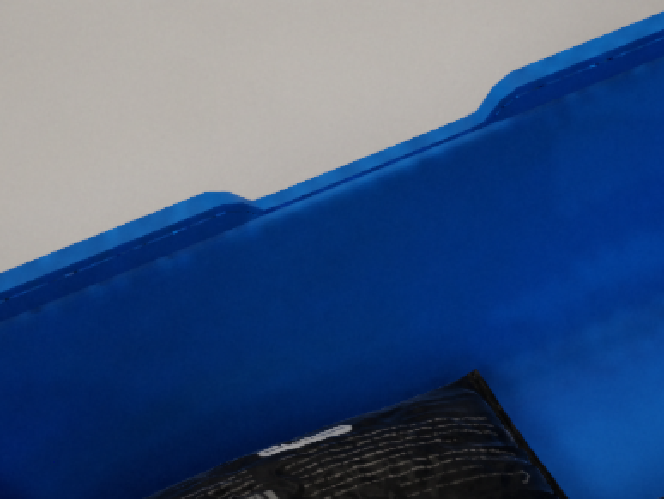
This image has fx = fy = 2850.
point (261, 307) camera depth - 28.5 inches
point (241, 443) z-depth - 28.9 inches
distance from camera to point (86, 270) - 27.4 inches
